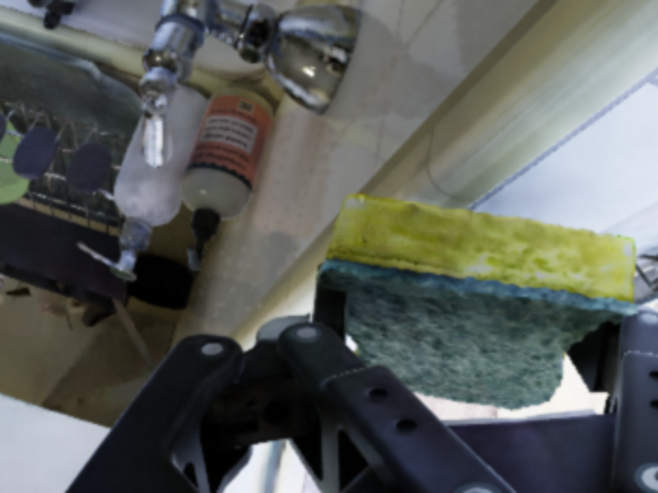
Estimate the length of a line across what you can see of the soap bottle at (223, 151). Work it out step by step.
Physical size ~ 6.6 cm
Endpoints: (194, 142), (259, 162)
Apparent size = sqrt((259 - 194)**2 + (162 - 142)**2) = 68 px
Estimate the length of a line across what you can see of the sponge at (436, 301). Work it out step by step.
Physical size ~ 6.7 cm
Endpoints: (316, 283), (599, 326)
Apparent size = sqrt((599 - 316)**2 + (326 - 283)**2) = 286 px
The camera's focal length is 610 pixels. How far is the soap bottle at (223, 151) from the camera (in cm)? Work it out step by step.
Depth = focal length * physical size / apparent size = 610 * 6.6 / 68 = 59.2 cm
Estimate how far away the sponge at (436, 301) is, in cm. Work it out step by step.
Depth = focal length * physical size / apparent size = 610 * 6.7 / 286 = 14.3 cm
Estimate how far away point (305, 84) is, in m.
0.324
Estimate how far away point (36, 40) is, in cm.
56.7
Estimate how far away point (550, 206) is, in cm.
16.9
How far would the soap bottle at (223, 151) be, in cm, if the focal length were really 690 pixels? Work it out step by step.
Depth = focal length * physical size / apparent size = 690 * 6.6 / 68 = 67.0 cm
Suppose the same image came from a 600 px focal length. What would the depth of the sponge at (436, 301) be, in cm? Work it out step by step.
Depth = focal length * physical size / apparent size = 600 * 6.7 / 286 = 14.1 cm
